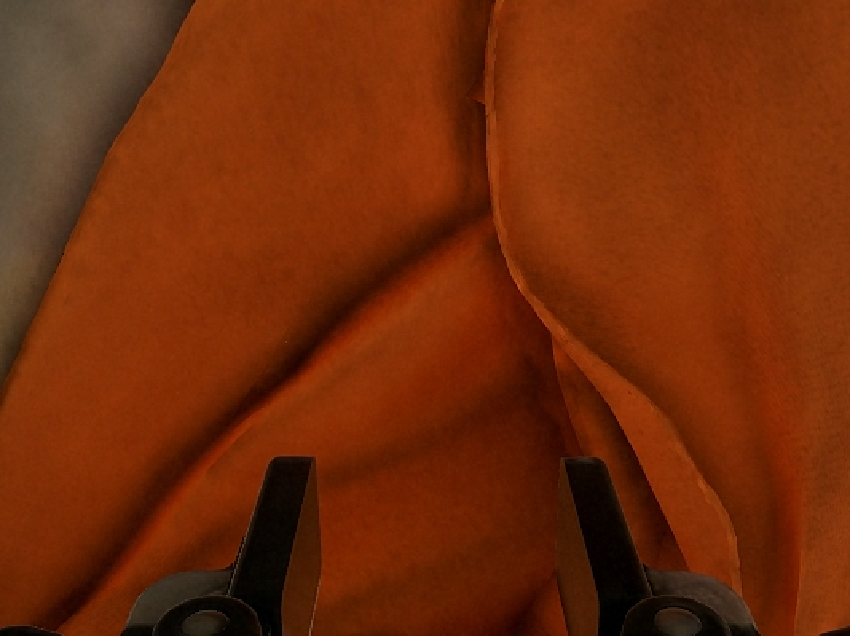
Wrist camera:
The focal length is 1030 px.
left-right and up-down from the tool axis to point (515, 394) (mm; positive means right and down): 21, 31
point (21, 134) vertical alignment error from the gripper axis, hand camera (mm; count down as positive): -44
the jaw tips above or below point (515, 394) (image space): below
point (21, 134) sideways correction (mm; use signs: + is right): -88
